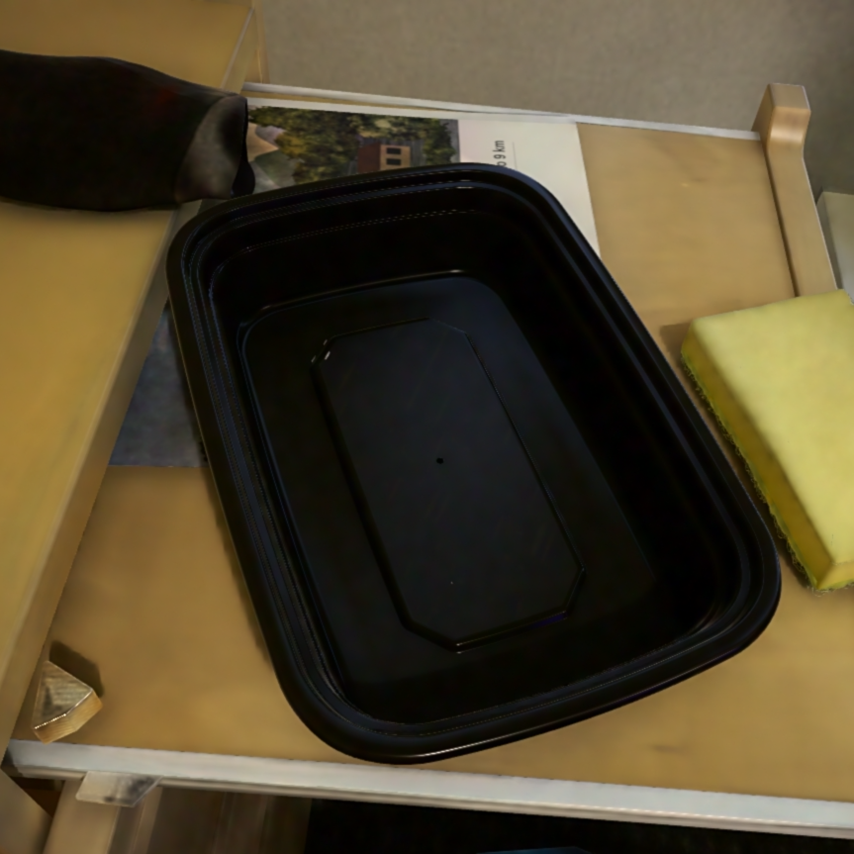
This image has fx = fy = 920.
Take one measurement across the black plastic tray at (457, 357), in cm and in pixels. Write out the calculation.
Physical span ≈ 15.3 cm
Opposite edges: (224, 519), (675, 373)
Span in the image = √((675 - 224)² + (519 - 373)²) = 474 px
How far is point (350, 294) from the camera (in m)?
0.37
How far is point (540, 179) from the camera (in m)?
0.43
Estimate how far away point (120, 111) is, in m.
0.35
